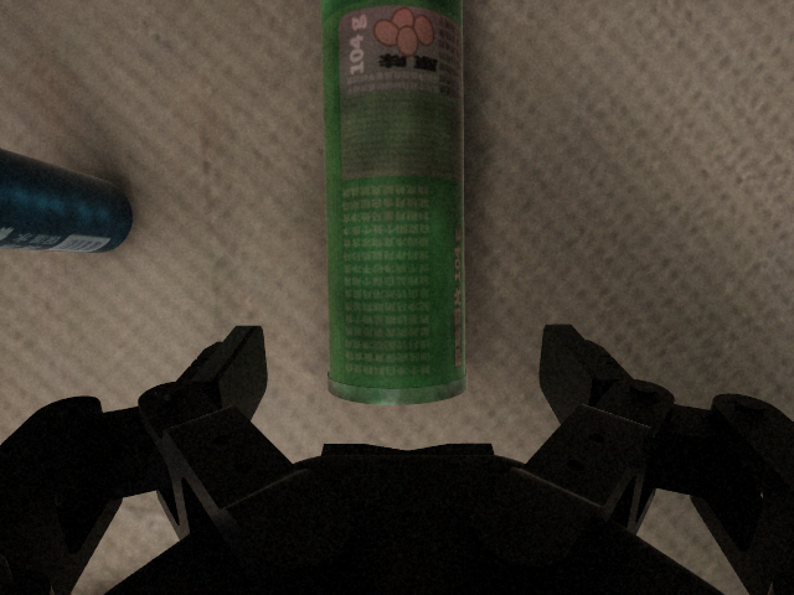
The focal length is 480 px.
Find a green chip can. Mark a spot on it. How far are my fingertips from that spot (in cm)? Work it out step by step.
Where the fingertips would meet: at (403, 345), depth: about 15.3 cm
Green chip can: at (369, 72), depth: about 18.8 cm
Ahead = object depth - fingertip depth = 18.8 - 15.3 = 3.5 cm
Right of the fingertips: about -1.3 cm
Down from the fingertips: about -10.4 cm
Total distance = sqrt(ahead^2 + right^2 + down^2) = sqrt(3.5^2 + (-1.3)^2 + (-10.4)^2) = 11.0 cm
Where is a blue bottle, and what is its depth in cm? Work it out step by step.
Pixel: (96, 223)
Edges: (63, 251), (67, 168)
Size in the image = sqrt((67 - 63)^2 + (251 - 168)^2) = 83 px
True size: about 3.7 cm
Distance from the camera = focal length * true size / size in the image = 480 * 3.7 / 83 = 21.4 cm
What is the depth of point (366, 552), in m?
0.06
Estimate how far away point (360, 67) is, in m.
0.19
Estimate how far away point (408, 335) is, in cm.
19.4
